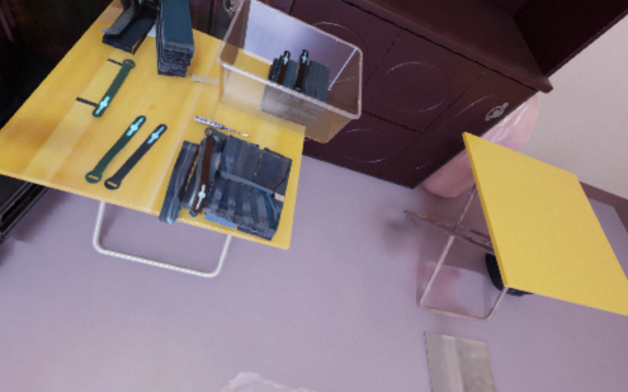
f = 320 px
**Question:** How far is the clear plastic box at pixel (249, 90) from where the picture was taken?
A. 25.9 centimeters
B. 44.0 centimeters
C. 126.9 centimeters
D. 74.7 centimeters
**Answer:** D. 74.7 centimeters

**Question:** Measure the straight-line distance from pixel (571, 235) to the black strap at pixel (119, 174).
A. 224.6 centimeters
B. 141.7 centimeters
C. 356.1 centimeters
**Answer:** B. 141.7 centimeters

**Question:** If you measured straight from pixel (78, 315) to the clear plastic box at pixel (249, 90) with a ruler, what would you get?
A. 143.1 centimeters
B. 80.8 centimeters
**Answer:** B. 80.8 centimeters

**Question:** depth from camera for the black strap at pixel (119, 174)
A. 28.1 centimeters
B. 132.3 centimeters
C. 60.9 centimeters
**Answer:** C. 60.9 centimeters

